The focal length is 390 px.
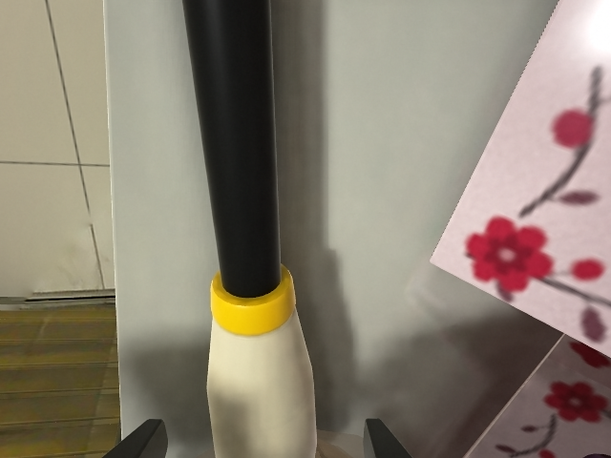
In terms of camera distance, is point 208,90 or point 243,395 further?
point 243,395

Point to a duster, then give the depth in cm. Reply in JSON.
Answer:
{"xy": [275, 402], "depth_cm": 9.7}

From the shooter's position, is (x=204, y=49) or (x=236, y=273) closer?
(x=204, y=49)

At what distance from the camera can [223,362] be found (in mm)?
94

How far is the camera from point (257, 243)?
0.261 ft

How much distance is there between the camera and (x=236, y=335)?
0.089 m

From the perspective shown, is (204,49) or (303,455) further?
(303,455)

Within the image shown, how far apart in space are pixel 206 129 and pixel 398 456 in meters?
0.080

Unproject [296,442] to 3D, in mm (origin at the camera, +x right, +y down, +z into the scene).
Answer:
(-2, 58, 107)

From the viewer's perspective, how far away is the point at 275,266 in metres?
0.086

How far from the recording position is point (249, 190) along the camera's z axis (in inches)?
2.88

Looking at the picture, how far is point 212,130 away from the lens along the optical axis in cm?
6.8

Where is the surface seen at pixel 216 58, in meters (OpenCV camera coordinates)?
(-0.014, -0.026, 0.061)

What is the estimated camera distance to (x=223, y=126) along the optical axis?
2.62 inches

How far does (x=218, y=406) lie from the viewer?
3.97 inches
